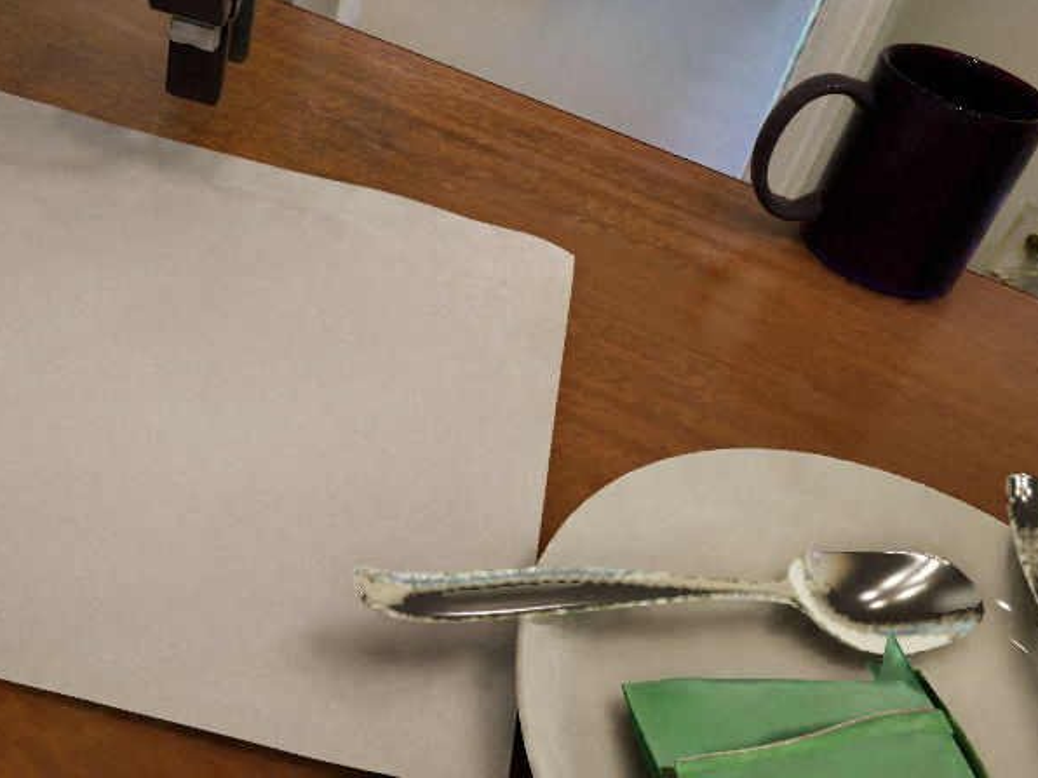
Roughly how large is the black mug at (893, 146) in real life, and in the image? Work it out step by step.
True size ~ 12.0 cm
Edges: (823, 262), (952, 50)
Size in the image = sqrt((952 - 823)**2 + (262 - 50)**2) = 248 px
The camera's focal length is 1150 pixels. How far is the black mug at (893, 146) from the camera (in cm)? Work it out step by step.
Distance from the camera = focal length * true size / size in the image = 1150 * 12.0 / 248 = 55.6 cm
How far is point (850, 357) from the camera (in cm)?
49.9
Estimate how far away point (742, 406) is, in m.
0.453
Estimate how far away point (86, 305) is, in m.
0.411
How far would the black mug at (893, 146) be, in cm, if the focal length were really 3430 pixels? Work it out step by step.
Distance from the camera = focal length * true size / size in the image = 3430 * 12.0 / 248 = 166.0 cm
